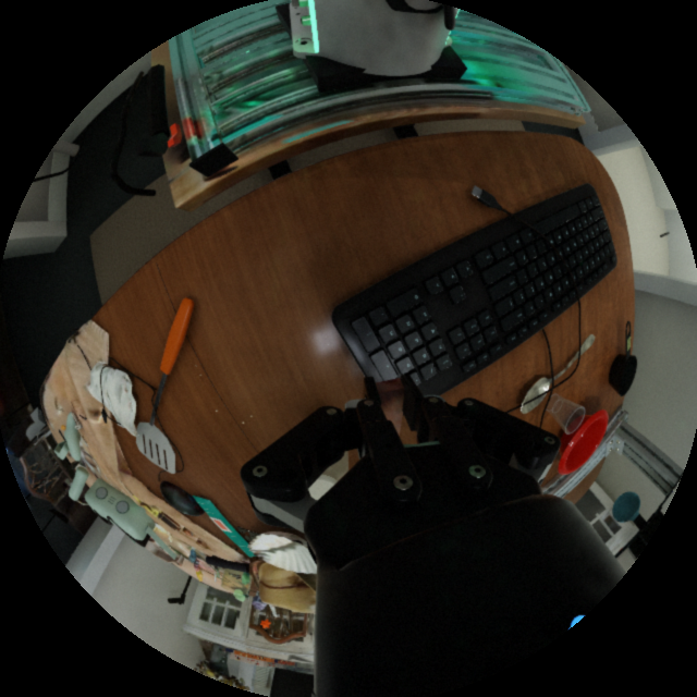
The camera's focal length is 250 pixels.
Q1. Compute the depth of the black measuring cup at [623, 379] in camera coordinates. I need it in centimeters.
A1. 28.1 cm

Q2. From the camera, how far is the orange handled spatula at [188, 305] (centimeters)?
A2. 22.7 cm

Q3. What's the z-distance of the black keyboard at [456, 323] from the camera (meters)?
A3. 0.238 m

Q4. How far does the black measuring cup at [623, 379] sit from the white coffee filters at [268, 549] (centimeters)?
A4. 83.5 cm

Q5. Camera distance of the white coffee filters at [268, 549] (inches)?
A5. 14.9 in

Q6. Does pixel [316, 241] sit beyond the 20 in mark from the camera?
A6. no

